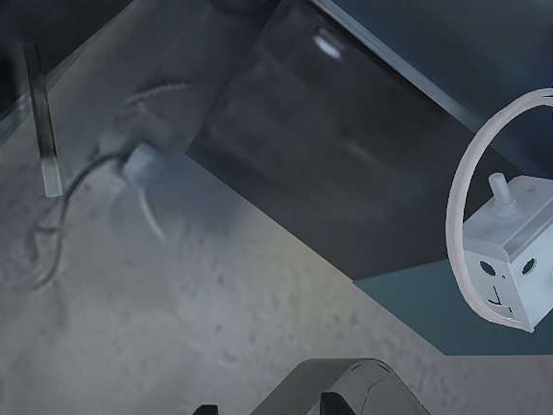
Could you check if the spot at pixel [408, 6] is closer to the camera than 60 inches? Return a boolean.
=> true
The spot at pixel [251, 159] and the spot at pixel [549, 252]: distance, in inches? Leave out the unit.
=> 31.7
Depth reading at the spot at pixel [327, 13], in inches? Leave out the unit.
=> 25.3
